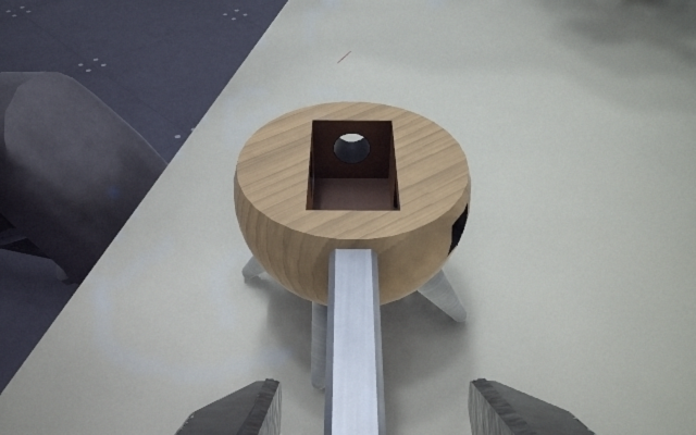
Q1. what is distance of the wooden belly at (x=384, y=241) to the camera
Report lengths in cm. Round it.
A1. 12 cm.

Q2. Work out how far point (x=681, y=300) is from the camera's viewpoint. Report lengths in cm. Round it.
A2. 17 cm.

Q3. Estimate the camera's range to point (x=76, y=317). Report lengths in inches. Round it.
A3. 6 in.

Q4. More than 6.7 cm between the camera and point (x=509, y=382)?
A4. Yep.

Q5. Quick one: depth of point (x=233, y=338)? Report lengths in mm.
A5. 158 mm.

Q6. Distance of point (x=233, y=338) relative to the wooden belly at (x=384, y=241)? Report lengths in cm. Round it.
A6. 6 cm.

